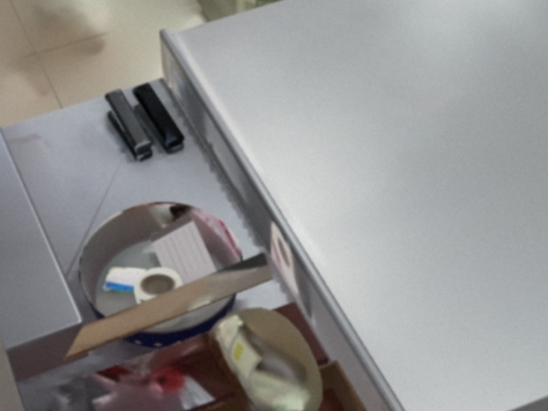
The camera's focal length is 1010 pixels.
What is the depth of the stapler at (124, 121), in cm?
148.9
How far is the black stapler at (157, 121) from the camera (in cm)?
150.8
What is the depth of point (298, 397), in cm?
108.5
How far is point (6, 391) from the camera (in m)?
0.834
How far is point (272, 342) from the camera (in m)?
1.114
